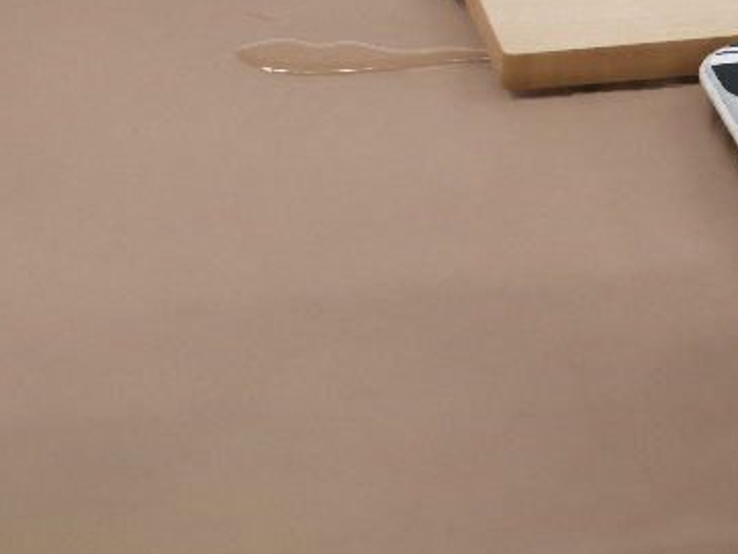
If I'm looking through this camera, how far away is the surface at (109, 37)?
Roughly 165 cm.
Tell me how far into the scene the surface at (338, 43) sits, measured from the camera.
Close to 164 cm.
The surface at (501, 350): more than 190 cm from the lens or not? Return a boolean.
False
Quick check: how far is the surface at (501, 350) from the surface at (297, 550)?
Approximately 14 cm.
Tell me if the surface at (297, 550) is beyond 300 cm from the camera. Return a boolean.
False
